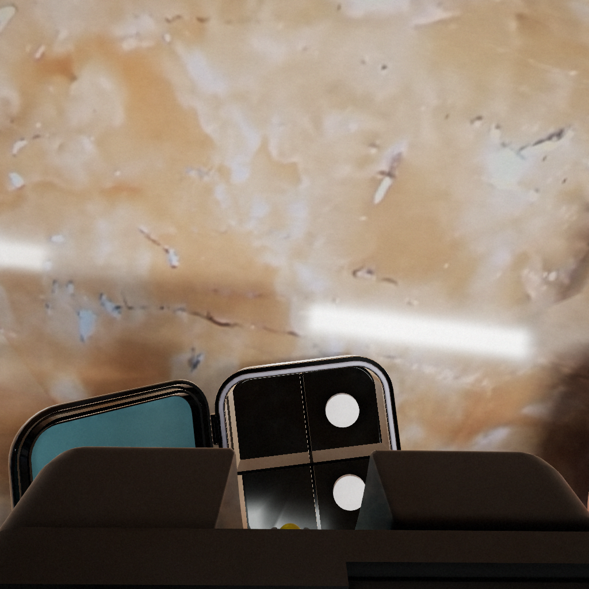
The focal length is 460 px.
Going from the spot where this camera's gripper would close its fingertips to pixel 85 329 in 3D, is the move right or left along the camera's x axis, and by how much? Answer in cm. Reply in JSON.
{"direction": "left", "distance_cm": 8.2}

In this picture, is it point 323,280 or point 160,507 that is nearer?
point 160,507

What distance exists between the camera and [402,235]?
0.187 metres

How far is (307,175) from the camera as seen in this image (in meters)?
0.188

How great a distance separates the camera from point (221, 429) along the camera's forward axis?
0.541ft

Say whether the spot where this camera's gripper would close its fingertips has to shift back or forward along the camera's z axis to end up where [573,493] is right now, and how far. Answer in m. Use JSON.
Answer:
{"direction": "back", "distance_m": 0.102}

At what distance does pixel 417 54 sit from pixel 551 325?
0.125 metres

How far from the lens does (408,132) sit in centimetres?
18.9

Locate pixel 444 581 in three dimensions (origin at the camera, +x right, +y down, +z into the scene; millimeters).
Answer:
(12, 23, 36)

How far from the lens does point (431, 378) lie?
184mm

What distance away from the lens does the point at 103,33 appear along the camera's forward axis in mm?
190

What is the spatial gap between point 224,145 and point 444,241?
3.89 inches

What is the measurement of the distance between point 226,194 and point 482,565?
0.553ft

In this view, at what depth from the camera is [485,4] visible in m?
0.193

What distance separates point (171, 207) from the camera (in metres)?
0.186

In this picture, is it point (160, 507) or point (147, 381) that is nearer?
point (160, 507)

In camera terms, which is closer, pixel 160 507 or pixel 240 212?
pixel 160 507

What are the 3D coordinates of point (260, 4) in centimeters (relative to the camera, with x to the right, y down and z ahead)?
(-1.4, -12.1, 19.2)

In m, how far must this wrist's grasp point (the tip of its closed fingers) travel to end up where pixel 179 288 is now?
0.100

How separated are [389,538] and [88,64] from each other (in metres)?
0.212

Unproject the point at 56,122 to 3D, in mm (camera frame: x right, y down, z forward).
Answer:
(-98, -71, 188)

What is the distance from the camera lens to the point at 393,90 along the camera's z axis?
0.624ft

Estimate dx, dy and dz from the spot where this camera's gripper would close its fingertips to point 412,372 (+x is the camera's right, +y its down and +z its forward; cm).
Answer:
(4.9, -4.8, 3.6)

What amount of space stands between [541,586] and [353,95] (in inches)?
7.36

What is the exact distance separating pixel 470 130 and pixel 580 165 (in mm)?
48
